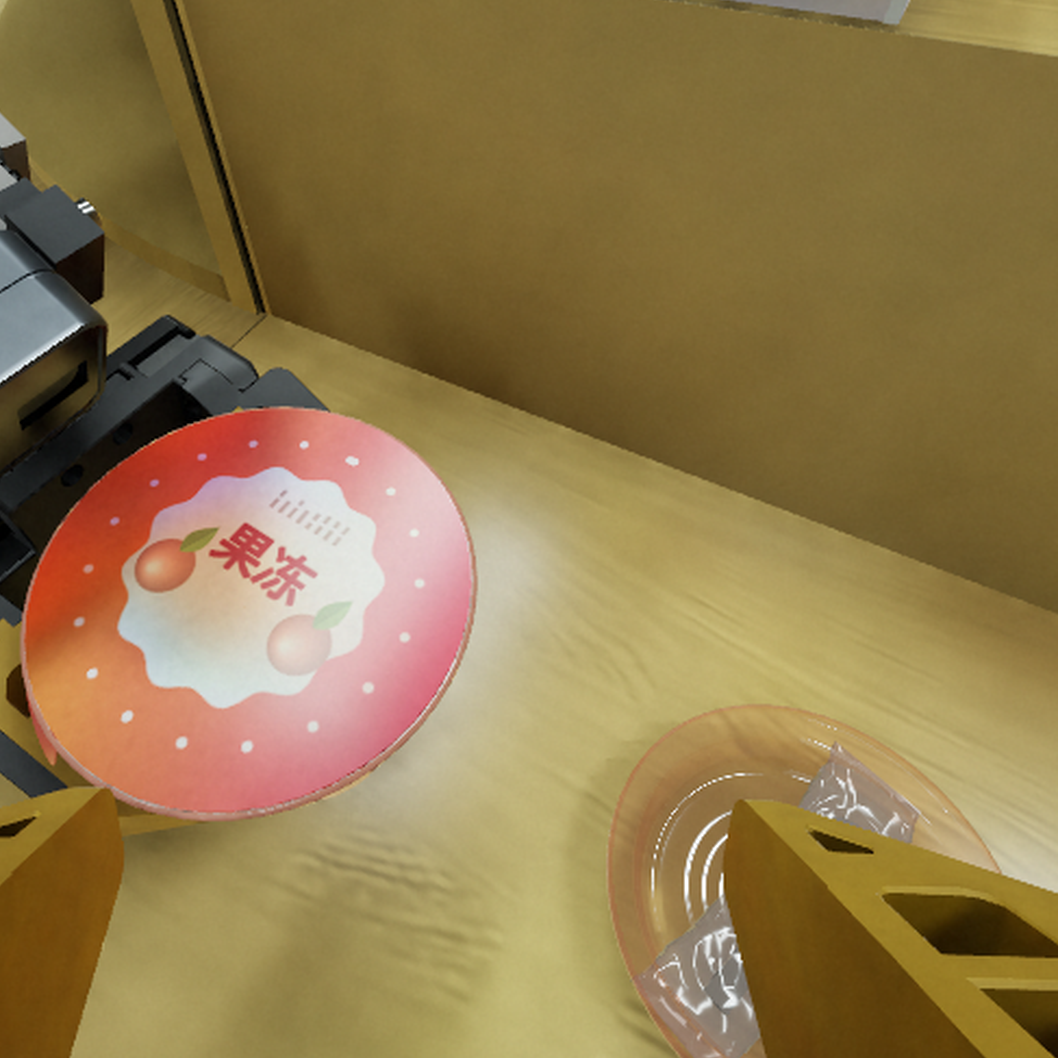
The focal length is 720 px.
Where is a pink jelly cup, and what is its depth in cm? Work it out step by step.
Pixel: (235, 565)
Edge pixels: (22, 659), (475, 569)
Size in the image = √((475 − 22)² + (659 − 569)²) = 462 px
True size ≈ 8.6 cm
Distance = focal length × true size ÷ size in the image = 720 × 8.6 ÷ 462 = 13.4 cm
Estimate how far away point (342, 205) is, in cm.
25.4
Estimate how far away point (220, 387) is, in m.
0.190
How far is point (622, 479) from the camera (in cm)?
25.9
